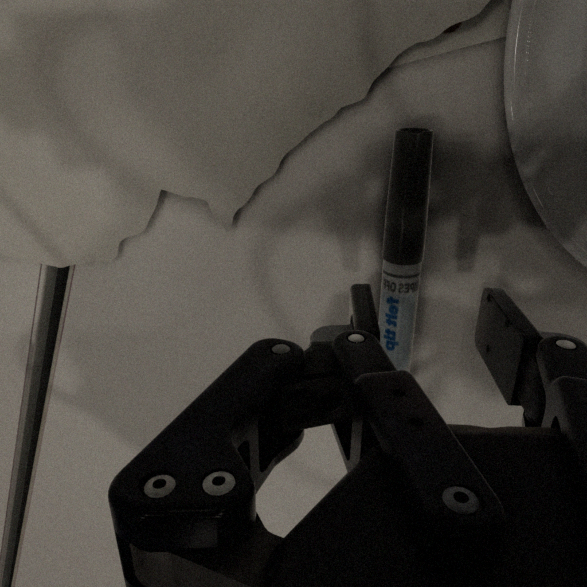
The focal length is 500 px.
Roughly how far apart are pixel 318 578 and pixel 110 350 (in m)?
0.17

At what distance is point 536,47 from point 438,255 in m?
0.07

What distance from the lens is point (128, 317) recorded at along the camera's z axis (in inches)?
8.35

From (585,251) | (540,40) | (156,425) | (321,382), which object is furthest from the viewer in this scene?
(156,425)

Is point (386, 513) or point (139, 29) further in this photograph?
point (139, 29)

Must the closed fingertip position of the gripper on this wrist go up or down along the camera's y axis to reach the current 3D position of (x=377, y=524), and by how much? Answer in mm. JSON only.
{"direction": "down", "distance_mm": 30}

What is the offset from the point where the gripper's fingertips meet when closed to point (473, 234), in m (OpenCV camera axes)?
(0.023, -0.028, 0.016)

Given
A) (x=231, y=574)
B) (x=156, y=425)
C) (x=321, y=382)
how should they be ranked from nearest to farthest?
(x=231, y=574) → (x=321, y=382) → (x=156, y=425)

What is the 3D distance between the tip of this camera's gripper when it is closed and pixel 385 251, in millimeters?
25

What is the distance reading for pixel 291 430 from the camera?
125 millimetres

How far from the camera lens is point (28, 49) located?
165 millimetres

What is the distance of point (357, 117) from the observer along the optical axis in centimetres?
17.3

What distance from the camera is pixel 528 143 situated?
163 mm

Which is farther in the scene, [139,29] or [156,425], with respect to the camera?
[156,425]

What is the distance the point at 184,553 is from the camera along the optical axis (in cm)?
8.0

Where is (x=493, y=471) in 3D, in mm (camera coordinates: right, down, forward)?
(35, 31, 88)

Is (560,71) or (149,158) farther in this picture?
(149,158)

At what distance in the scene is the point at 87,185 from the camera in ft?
0.61

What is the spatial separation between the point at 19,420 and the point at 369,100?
0.699 ft

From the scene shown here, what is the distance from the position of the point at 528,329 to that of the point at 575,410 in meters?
0.04

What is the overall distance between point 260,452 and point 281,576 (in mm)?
52

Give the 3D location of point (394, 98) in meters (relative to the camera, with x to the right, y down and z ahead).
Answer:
(0.034, -0.067, 0.170)

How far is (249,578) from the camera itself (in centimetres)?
7.6

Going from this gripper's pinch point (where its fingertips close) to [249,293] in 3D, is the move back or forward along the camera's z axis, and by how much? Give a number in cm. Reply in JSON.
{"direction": "forward", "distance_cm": 3.2}

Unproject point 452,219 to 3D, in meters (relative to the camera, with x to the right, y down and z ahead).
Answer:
(0.059, -0.028, 0.186)

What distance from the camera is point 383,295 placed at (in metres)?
0.19

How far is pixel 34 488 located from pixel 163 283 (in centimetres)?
14.2
